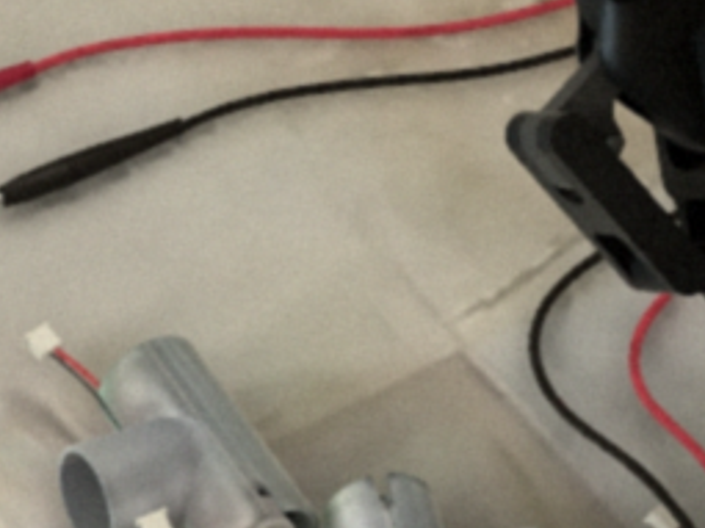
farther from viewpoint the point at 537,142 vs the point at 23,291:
The point at 23,291.
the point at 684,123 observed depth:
1.13 meters.
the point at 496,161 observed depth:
1.39 meters.
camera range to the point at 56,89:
1.41 meters.
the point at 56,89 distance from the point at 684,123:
0.33 meters.
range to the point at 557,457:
1.31 meters.
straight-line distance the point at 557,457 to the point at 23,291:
0.17 meters.
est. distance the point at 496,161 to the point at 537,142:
0.28 meters.
